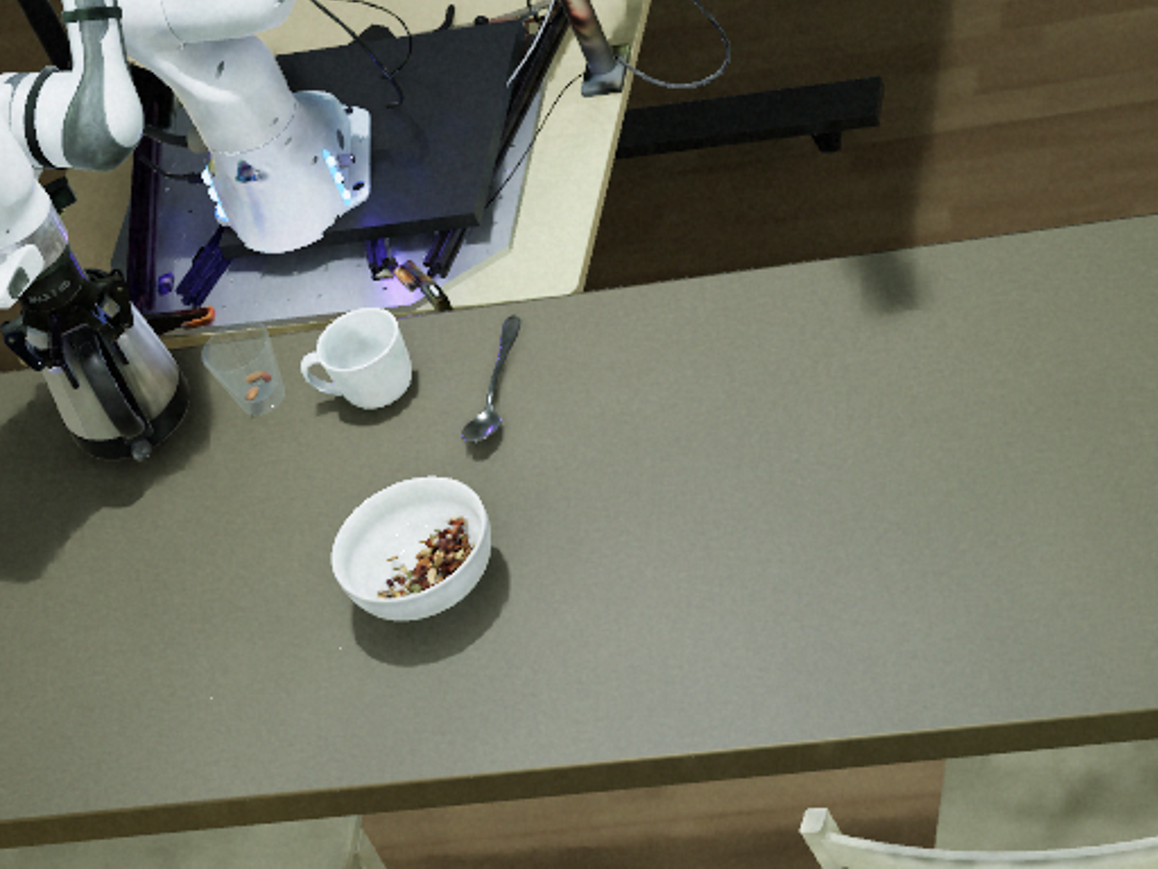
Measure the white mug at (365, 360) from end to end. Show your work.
Physical span: about 10.5 cm
Endpoints: (325, 330), (404, 389)
Span in the image = sqrt((404 - 325)^2 + (389 - 330)^2) = 99 px
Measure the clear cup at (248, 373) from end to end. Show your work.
Physical span: about 10.1 cm
Endpoints: (225, 325), (267, 411)
Span in the image = sqrt((267 - 225)^2 + (411 - 325)^2) = 96 px
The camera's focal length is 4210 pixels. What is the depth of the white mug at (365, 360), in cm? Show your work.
Distance from the camera = focal length * physical span / span in the image = 4210 * 10.5 / 99 = 446.5 cm
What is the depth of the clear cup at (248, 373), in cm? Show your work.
Distance from the camera = focal length * physical span / span in the image = 4210 * 10.1 / 96 = 442.9 cm
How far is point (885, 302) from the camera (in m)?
4.28
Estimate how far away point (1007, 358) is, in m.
4.17
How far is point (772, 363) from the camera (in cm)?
427.8
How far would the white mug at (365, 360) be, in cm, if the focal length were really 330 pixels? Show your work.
Distance from the camera = focal length * physical span / span in the image = 330 * 10.5 / 99 = 35.0 cm
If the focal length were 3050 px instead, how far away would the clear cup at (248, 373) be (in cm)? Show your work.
Distance from the camera = focal length * physical span / span in the image = 3050 * 10.1 / 96 = 320.9 cm
